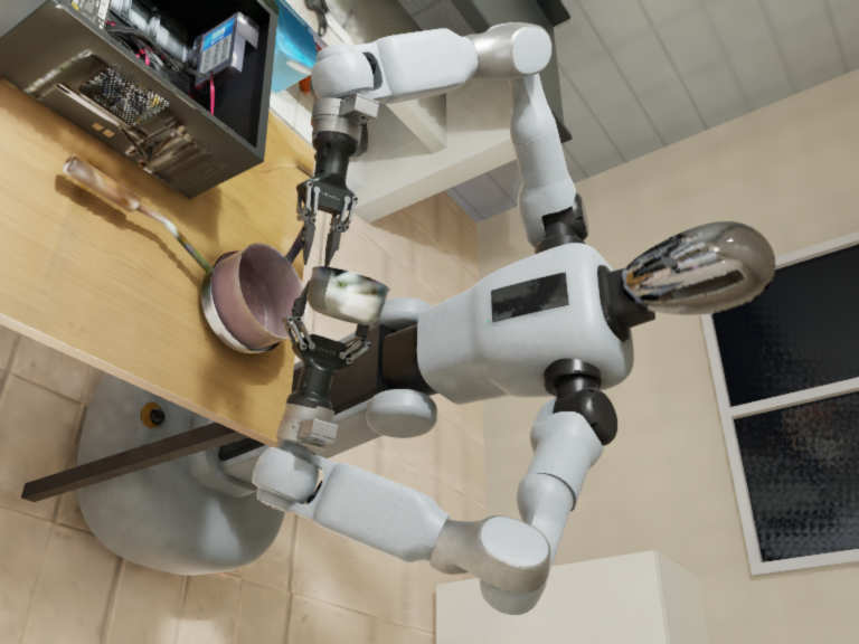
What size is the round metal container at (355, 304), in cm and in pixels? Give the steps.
True size ≈ 11.6 cm
Edge pixels: (308, 285), (383, 306)
Size in the image = √((383 − 308)² + (306 − 285)²) = 78 px
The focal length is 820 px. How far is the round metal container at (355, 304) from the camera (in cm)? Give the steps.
Distance = focal length × true size ÷ size in the image = 820 × 11.6 ÷ 78 = 121.9 cm
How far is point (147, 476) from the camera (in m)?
1.860
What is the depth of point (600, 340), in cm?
141.0
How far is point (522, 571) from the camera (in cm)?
107.6
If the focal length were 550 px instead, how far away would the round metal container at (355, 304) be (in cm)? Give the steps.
Distance = focal length × true size ÷ size in the image = 550 × 11.6 ÷ 78 = 81.8 cm
